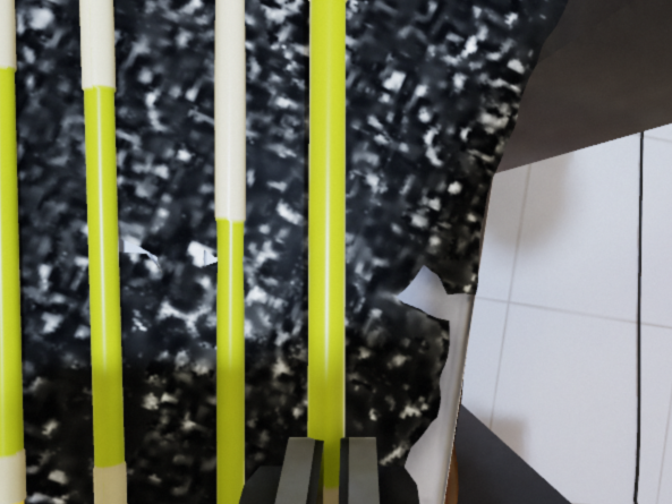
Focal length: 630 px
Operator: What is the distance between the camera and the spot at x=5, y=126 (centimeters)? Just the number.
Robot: 15.5
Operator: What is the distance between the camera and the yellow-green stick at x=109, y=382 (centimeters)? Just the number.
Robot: 15.8
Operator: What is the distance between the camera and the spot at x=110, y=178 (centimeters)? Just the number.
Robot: 15.8
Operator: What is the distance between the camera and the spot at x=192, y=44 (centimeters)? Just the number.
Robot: 16.4
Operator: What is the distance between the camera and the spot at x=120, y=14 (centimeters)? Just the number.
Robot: 16.2
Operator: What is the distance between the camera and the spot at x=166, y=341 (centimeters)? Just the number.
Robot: 16.5
